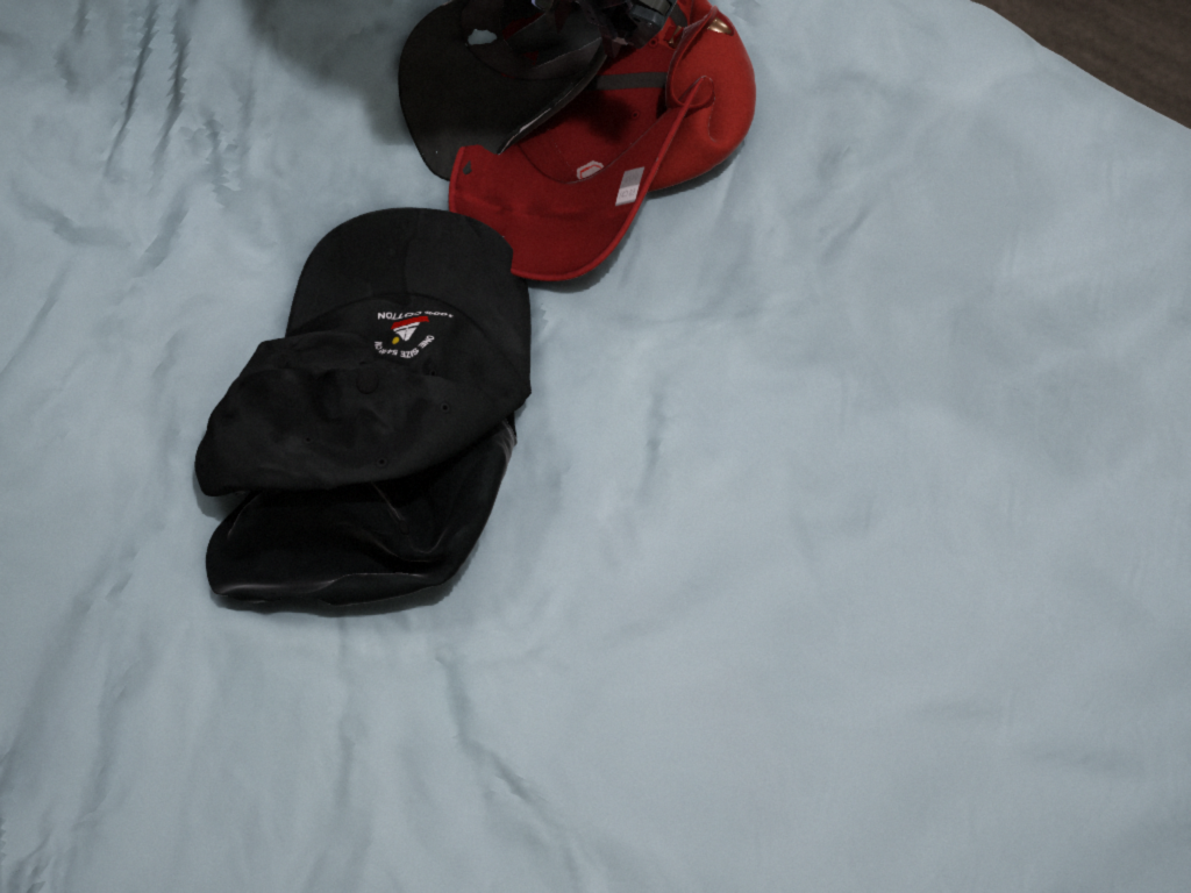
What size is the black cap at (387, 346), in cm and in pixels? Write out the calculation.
Real span ≈ 20.3 cm
Edges: (252, 354), (531, 339)
Span in the image = √((531 - 252)² + (354 - 339)²) = 279 px
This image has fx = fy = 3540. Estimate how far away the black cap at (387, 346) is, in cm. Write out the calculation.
Depth = focal length × real span / span in the image = 3540 × 20.3 / 279 = 257.6 cm
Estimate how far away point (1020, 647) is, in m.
2.407
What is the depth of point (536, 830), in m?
2.330
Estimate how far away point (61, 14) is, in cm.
251.6
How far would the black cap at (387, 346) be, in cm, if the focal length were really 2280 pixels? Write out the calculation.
Depth = focal length × real span / span in the image = 2280 × 20.3 / 279 = 165.9 cm
